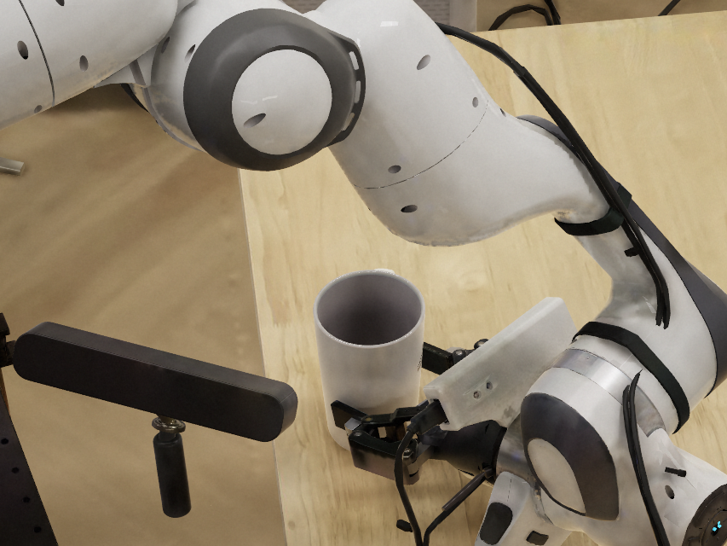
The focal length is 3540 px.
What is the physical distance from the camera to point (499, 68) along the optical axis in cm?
306.3

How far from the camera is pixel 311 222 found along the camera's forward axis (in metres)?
2.927

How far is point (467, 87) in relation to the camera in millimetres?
2337

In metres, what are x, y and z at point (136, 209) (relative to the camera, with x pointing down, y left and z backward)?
(-0.071, 0.252, -3.941)

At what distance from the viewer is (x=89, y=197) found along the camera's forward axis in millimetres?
3957

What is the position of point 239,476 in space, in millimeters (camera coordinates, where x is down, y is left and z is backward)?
(209, 128, -3647)

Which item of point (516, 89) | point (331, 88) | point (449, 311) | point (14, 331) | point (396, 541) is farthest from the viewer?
point (14, 331)

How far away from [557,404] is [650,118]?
61.7cm

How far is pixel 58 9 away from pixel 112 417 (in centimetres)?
154.9

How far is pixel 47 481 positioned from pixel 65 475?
0.064 ft

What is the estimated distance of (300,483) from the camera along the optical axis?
271.6 cm

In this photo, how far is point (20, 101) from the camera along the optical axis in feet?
7.247

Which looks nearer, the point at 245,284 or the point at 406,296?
the point at 406,296

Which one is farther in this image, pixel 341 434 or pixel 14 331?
pixel 14 331

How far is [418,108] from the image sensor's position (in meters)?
2.311

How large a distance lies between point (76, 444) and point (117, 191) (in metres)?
0.388

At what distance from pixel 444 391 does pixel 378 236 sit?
403 millimetres

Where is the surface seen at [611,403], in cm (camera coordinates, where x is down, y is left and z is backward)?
(9.0, -17.1, -244.6)

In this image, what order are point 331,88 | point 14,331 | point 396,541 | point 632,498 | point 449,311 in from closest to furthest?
point 331,88 < point 632,498 < point 396,541 < point 449,311 < point 14,331

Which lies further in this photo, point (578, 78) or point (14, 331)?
point (14, 331)

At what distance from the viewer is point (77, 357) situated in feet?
6.977

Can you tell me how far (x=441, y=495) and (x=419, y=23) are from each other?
50.9 cm

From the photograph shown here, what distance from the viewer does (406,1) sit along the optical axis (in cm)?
232.5
